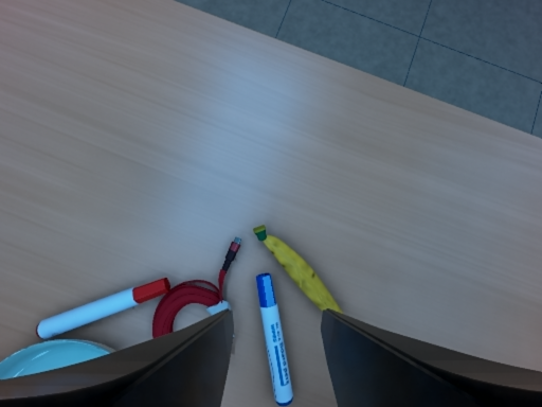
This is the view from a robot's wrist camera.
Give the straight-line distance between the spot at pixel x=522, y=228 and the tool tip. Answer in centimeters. ~35.3 centimetres
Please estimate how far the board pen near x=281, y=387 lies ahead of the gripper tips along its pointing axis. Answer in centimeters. ~7.2 centimetres
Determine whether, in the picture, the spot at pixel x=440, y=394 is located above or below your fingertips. below
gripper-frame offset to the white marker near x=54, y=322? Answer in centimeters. left: 21.2 centimetres, down: 12.9 centimetres, forward: 9.8 centimetres
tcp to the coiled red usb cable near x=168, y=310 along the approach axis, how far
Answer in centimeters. ~11.3 centimetres
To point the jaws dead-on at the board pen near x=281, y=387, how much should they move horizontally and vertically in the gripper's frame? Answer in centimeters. right: 0.7 centimetres, down: 18.7 centimetres
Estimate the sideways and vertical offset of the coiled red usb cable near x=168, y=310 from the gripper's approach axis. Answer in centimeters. left: 10.6 centimetres, down: 12.8 centimetres
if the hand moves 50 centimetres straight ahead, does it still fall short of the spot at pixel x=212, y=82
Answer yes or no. no
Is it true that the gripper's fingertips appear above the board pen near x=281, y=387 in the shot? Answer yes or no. yes
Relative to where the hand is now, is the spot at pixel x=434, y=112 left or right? right
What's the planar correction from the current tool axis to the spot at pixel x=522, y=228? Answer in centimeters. right: 29.1 centimetres, down: 7.6 centimetres
